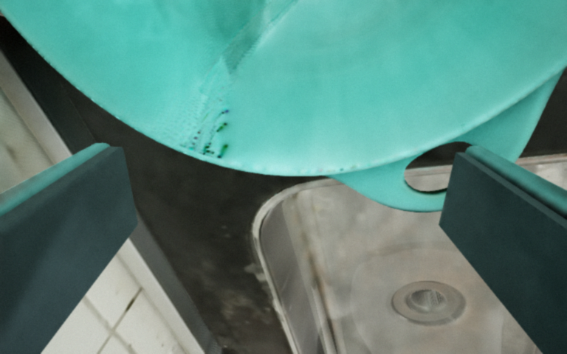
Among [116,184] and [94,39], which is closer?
[116,184]

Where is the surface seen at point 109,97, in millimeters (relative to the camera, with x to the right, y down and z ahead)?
(-72, -33, 135)

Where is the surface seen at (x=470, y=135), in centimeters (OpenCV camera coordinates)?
(7.1, -1.6, 12.4)

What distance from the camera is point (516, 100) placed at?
10.1 centimetres

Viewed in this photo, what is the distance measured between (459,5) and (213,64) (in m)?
0.115

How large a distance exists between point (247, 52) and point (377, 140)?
3.56 inches

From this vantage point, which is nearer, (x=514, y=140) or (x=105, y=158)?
(x=105, y=158)

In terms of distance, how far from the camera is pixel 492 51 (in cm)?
11.6

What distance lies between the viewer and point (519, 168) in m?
0.064

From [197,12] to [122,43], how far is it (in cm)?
4.6

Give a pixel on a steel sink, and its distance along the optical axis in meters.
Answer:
(275,230), 0.350 meters

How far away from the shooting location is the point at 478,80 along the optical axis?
11.5 cm

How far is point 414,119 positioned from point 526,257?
8.1cm

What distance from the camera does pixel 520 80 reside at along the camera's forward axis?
10.2 centimetres

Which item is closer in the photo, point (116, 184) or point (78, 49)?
point (116, 184)

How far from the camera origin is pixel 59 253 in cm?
5.5

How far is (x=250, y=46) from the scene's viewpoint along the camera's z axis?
6.98 inches

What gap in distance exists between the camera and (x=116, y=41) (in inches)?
5.76
